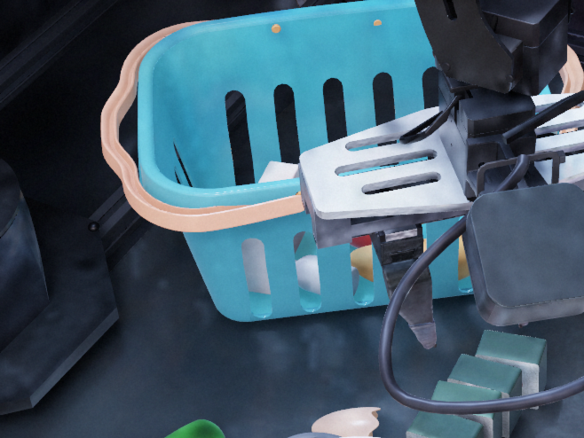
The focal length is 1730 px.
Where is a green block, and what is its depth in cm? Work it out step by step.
Location: (499, 375)
Endpoints: (453, 368), (521, 385)
Apparent span = √((521 − 453)² + (385 − 368)²) = 70 px
Physical span ≈ 3.9 cm
Distance = focal length × physical span / apparent span = 1730 × 3.9 / 70 = 96.4 cm
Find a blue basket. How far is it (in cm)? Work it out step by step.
Location: (199, 66)
Endpoints: (257, 14), (294, 316)
Apparent span = √((294 − 257)² + (316 − 14)²) = 304 px
Physical span ≈ 19.5 cm
Distance = focal length × physical span / apparent span = 1730 × 19.5 / 304 = 111.0 cm
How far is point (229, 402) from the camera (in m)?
1.020
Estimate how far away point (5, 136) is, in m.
1.238
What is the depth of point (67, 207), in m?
1.171
